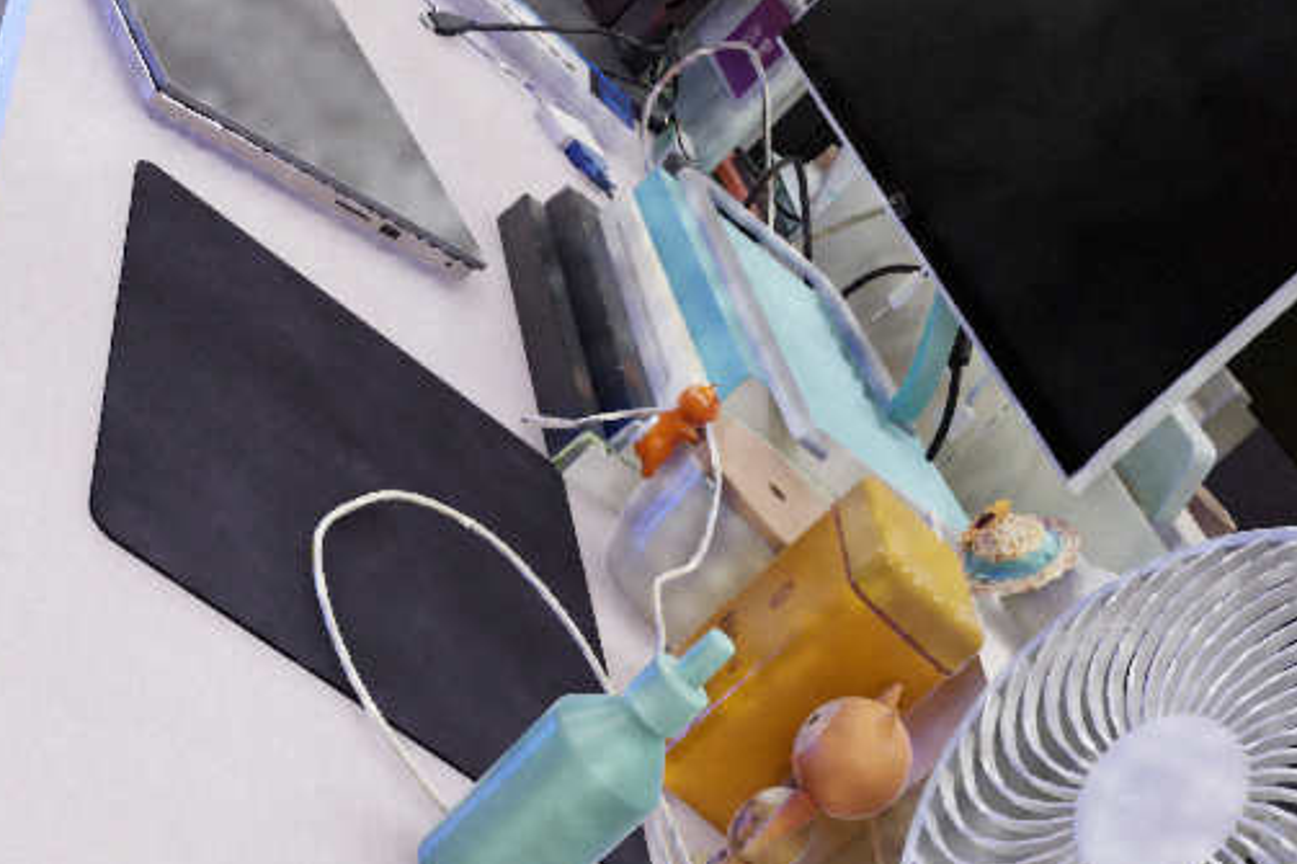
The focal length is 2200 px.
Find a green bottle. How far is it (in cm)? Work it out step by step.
Position in the image: (558, 800)
Edge pixels: (534, 722), (636, 825)
Span in the image = √((636 - 534)² + (825 - 722)²) = 145 px
Actual span ≈ 4.3 cm
Depth = focal length × actual span / span in the image = 2200 × 4.3 / 145 = 65.2 cm
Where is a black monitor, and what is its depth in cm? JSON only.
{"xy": [1107, 166], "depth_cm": 103.5}
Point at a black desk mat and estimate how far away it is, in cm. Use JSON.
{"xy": [297, 380], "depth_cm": 88.7}
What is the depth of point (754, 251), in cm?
128.3
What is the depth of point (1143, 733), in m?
0.583
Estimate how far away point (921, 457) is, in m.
1.191
